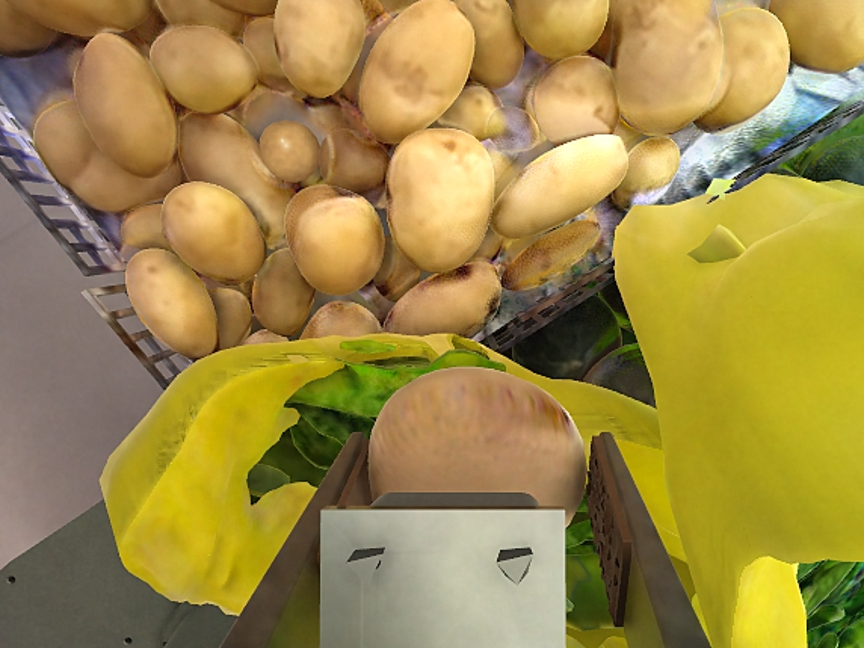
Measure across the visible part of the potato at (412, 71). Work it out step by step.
Actual span ≈ 10.8 cm
Edge pixels: (364, 120), (468, 16)
Span in pixels = √((468 − 364)² + (120 − 16)²) = 147 px
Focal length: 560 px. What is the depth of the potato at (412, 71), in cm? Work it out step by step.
Distance = focal length × actual span ÷ span in pixels = 560 × 10.8 ÷ 147 = 41.1 cm
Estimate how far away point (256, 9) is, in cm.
42.3
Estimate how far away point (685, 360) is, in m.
0.260
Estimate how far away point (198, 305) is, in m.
0.450
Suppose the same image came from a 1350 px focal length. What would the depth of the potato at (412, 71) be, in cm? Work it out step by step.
Distance = focal length × actual span ÷ span in pixels = 1350 × 10.8 ÷ 147 = 99.2 cm
